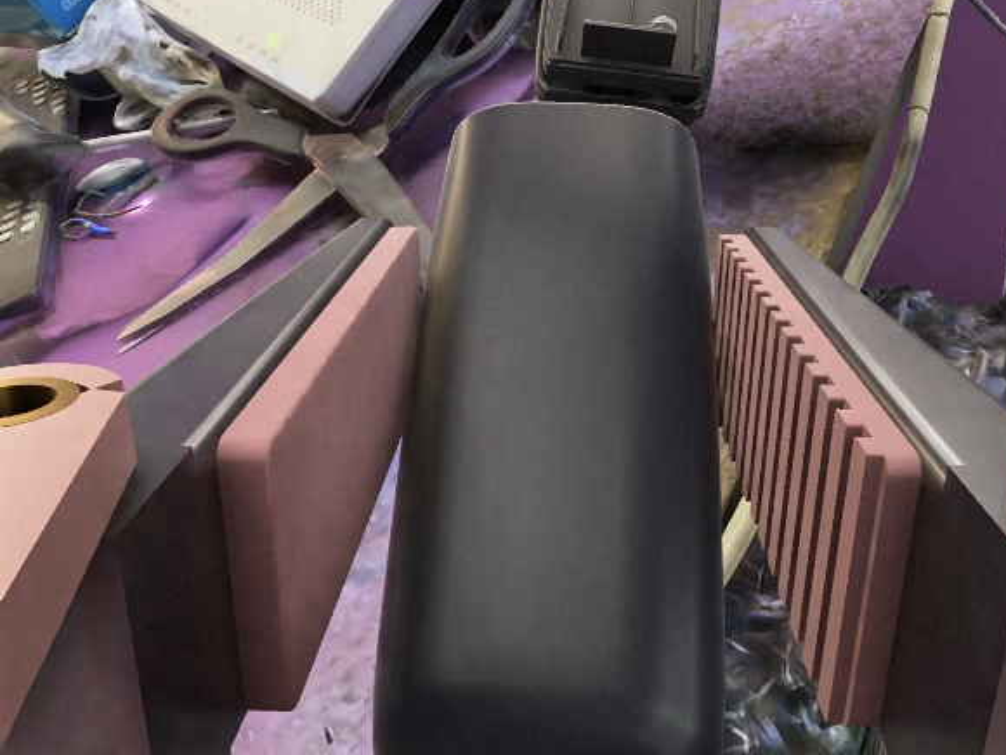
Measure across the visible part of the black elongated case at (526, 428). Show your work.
True size ≈ 3.2 cm
Endpoints: (404, 428), (717, 428)
Size in pixels = 717 − 404 = 313 px
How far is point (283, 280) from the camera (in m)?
0.080
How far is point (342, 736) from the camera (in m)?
0.232
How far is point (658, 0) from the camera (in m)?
0.169
